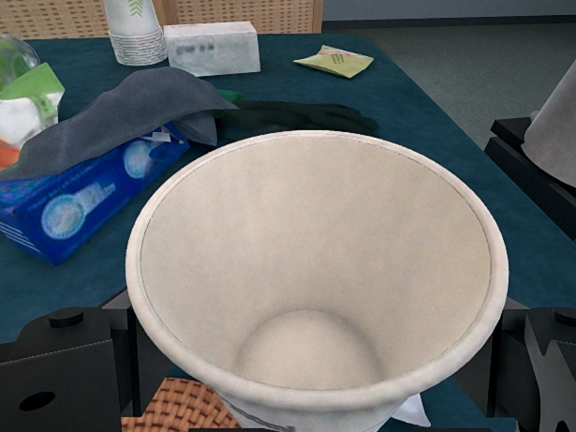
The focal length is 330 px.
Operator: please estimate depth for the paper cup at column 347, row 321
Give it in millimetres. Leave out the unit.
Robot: 136
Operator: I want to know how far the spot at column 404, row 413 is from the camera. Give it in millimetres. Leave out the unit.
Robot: 158
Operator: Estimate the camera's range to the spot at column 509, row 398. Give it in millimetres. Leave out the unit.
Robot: 61
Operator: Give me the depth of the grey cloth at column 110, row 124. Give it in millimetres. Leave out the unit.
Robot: 250
